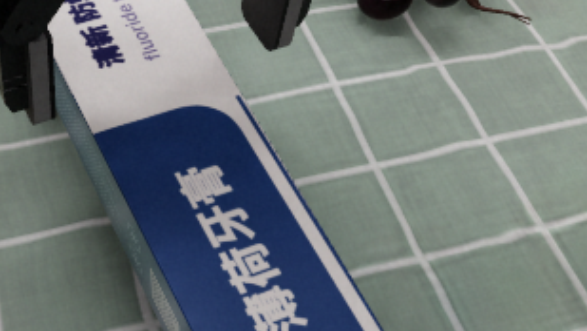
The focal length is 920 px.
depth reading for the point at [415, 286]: 312mm
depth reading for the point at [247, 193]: 270mm
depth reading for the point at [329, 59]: 364mm
